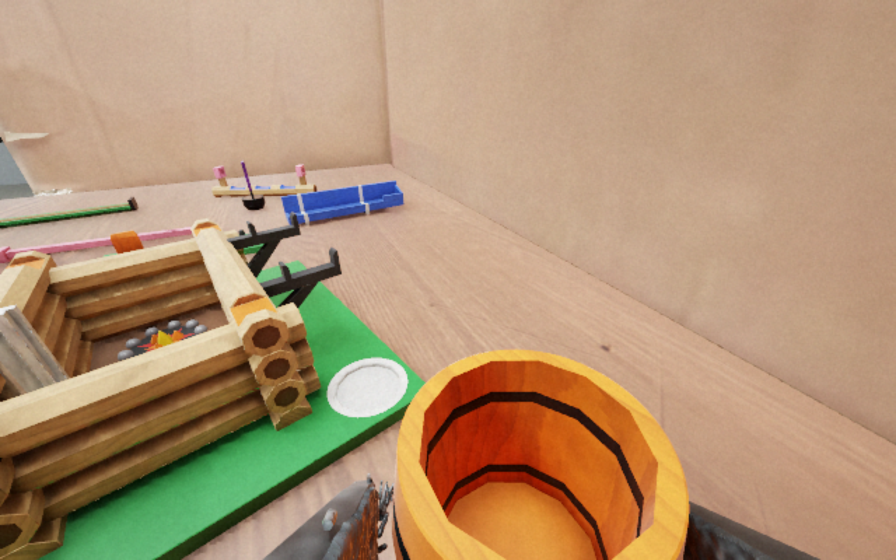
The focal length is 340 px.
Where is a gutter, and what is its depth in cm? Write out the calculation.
Position in the image: (364, 198)
Opposite edges: (284, 212), (402, 195)
Size in the image = sqrt((402 - 284)**2 + (212 - 195)**2) = 119 px
True size ~ 18.5 cm
Distance = focal length * true size / size in the image = 340 * 18.5 / 119 = 52.9 cm
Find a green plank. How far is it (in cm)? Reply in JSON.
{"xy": [38, 217], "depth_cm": 53.7}
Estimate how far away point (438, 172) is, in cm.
67.0
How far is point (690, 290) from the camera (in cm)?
27.1
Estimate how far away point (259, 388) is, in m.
0.183
